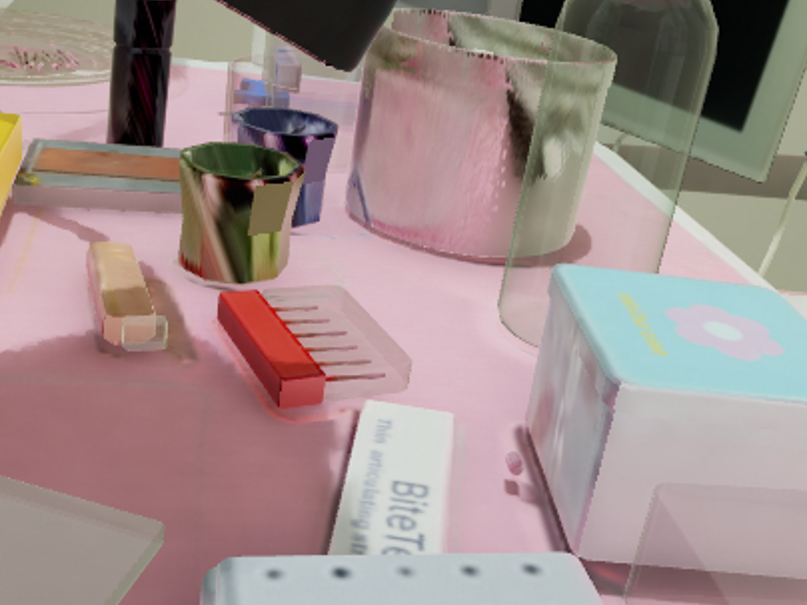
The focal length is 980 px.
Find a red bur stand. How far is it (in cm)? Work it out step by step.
Pixel: (306, 332)
Edge pixels: (239, 351), (392, 339)
Size in the image = sqrt((392 - 239)^2 + (351 - 339)^2) = 153 px
Real size ≈ 3.3 cm
Distance from the camera = focal length * real size / size in the image = 980 * 3.3 / 153 = 21.1 cm
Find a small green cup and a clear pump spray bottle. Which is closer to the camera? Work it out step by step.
Small green cup: at (252, 214), depth ≈ 23.4 cm
Clear pump spray bottle: at (620, 90), depth ≈ 20.6 cm
Compare the depths: 20.6 < 23.4
Closer to the camera: clear pump spray bottle
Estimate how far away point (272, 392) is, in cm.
19.4
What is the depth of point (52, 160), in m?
0.29
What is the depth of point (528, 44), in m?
0.33
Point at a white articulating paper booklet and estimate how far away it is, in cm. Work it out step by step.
Pixel: (396, 440)
Edge pixels: (345, 476), (450, 484)
Size in the image = sqrt((450 - 345)^2 + (484 - 476)^2) = 105 px
Real size ≈ 1.9 cm
Distance from the camera = focal length * real size / size in the image = 980 * 1.9 / 105 = 17.7 cm
